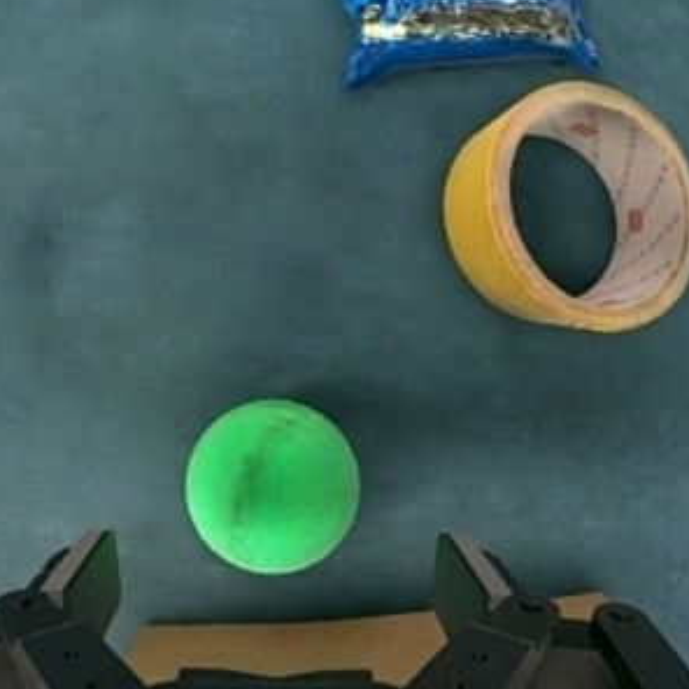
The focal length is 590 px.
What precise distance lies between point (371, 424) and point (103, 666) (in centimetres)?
18.3

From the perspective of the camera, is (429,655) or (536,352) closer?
(429,655)

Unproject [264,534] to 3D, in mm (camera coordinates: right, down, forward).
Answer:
(-25, 60, 180)

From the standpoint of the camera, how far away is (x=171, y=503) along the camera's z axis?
0.238 metres

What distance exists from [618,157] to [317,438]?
6.73 inches

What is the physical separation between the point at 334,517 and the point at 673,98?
0.843 feet

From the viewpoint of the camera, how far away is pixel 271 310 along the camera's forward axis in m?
0.237

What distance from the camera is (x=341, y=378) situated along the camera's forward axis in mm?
242

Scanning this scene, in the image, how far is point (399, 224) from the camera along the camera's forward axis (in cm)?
24.1

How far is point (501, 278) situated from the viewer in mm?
208

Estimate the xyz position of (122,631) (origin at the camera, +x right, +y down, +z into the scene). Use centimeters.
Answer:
(-10.4, 13.2, 23.9)

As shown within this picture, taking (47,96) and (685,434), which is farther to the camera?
(685,434)

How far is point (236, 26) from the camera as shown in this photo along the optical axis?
0.227 m

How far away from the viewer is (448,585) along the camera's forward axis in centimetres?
13.3

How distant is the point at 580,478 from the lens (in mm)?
259

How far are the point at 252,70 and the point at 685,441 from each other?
0.859ft

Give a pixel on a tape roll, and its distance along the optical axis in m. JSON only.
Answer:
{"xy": [634, 182], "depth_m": 0.228}

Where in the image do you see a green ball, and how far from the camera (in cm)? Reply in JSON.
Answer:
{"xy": [266, 476], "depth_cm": 18.0}
